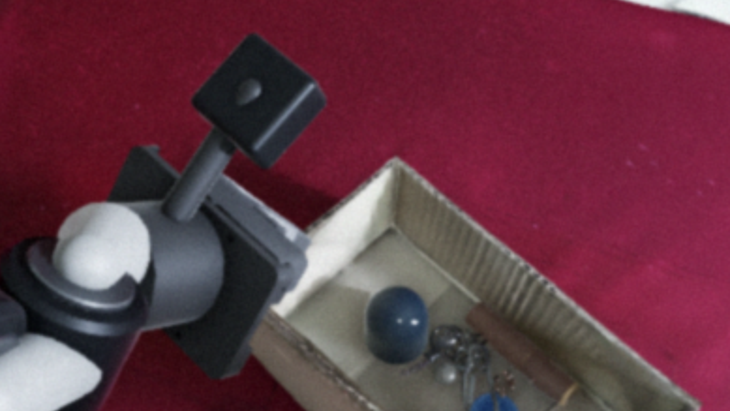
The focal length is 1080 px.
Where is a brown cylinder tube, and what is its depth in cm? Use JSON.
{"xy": [511, 336], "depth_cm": 59.8}
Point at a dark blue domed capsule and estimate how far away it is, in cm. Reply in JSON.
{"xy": [410, 319], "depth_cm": 57.9}
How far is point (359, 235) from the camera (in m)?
0.63
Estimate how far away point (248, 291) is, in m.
0.48
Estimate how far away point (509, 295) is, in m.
0.59
